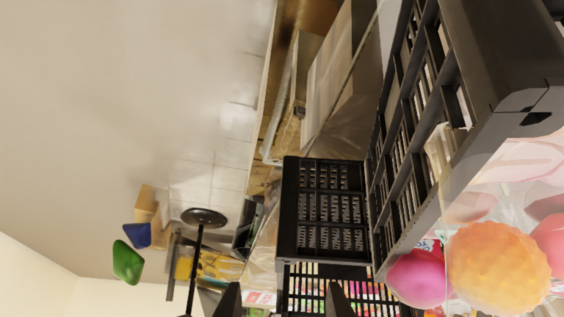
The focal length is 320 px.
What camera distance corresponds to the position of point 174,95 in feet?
4.756

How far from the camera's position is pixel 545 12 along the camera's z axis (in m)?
0.105

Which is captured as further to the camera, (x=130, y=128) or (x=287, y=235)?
(x=130, y=128)

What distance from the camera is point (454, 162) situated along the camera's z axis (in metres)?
0.126

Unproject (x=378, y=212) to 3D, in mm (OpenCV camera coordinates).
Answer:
(95, 53, 316)

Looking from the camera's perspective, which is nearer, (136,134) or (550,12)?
(550,12)

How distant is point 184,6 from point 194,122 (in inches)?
24.36

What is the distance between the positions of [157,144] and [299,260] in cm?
161.0

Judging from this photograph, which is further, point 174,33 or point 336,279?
point 174,33

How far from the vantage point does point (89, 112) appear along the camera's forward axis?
1.592 metres

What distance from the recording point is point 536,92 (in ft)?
0.295

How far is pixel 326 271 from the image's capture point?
708 mm

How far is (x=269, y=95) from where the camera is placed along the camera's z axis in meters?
0.751

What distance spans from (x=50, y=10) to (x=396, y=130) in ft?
4.464

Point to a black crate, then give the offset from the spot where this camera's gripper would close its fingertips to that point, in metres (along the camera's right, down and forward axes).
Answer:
(344, 262), offset (0.066, 0.066, 0.235)

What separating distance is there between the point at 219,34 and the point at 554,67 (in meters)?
1.200

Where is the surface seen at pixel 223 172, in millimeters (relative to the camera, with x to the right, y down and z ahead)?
(-360, 84, 1989)

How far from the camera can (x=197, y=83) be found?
1381 millimetres
